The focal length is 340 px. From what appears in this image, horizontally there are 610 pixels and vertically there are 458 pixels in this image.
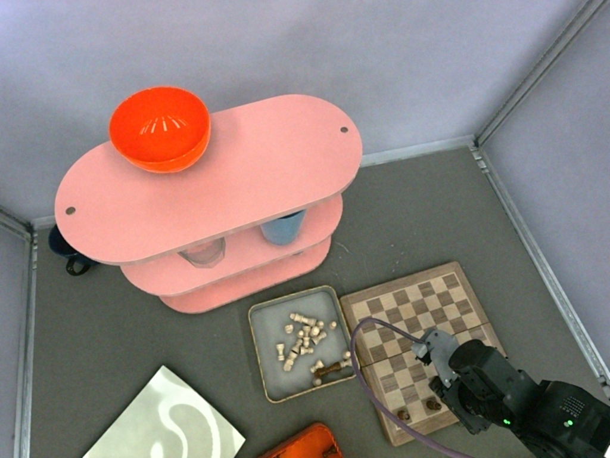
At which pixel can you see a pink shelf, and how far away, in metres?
[298, 151], 0.457 metres

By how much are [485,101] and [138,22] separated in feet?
2.548

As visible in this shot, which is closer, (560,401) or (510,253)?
(560,401)

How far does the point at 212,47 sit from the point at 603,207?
81.6 cm

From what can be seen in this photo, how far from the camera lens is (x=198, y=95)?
593 mm

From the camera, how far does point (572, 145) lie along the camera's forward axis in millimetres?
732

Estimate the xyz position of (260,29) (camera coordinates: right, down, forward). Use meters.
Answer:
(-0.068, -0.303, 0.513)

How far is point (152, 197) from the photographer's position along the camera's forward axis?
41.7 centimetres

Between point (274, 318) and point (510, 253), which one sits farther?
point (510, 253)

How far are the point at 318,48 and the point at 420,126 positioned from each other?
0.405 metres

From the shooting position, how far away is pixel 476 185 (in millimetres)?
888

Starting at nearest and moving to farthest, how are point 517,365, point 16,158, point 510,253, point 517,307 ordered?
point 16,158
point 517,365
point 517,307
point 510,253

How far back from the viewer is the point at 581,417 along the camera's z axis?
359 mm

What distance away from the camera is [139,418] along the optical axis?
0.621 m

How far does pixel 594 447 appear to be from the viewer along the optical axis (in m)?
0.340

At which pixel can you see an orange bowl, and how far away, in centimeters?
[167, 125], 44.0 centimeters

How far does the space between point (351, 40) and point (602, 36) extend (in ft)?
1.589

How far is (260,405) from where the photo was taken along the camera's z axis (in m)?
0.654

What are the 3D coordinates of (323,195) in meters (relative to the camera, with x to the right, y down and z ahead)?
(0.024, -0.042, 0.432)
